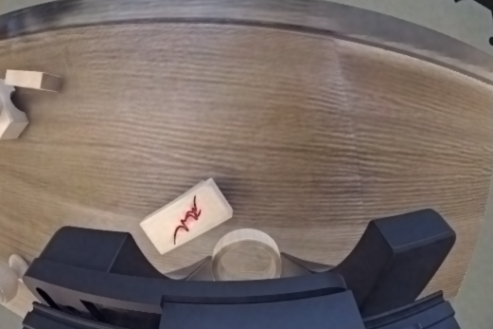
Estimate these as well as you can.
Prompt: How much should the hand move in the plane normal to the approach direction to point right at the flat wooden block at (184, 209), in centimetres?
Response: Left: 3.9 centimetres, up: 2.0 centimetres

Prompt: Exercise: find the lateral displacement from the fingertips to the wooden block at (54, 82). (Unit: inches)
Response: Left: 7.0 inches

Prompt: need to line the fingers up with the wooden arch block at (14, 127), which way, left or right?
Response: Left

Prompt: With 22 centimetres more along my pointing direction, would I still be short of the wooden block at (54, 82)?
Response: No

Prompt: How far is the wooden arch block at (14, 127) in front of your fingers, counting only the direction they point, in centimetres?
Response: 7.7 centimetres

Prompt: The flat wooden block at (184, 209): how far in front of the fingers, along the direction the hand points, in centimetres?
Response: 2.6 centimetres

